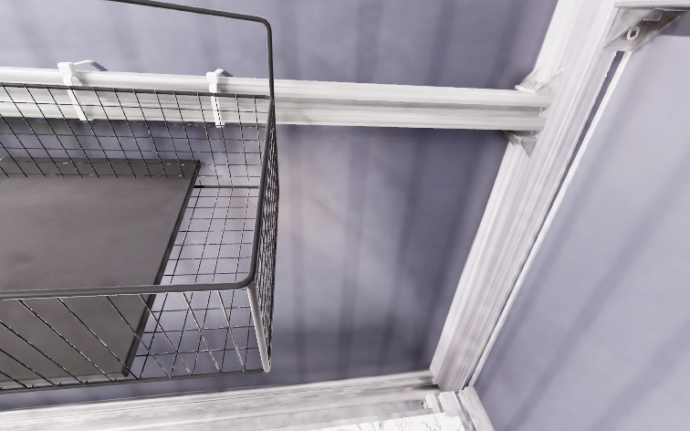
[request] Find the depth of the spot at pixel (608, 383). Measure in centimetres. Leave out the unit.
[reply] 25.7
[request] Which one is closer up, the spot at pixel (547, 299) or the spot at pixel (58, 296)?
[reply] spot at pixel (58, 296)
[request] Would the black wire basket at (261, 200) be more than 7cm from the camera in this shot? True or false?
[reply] true
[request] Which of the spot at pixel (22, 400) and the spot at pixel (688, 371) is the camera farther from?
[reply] spot at pixel (22, 400)
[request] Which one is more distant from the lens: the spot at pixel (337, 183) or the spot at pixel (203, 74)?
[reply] spot at pixel (337, 183)
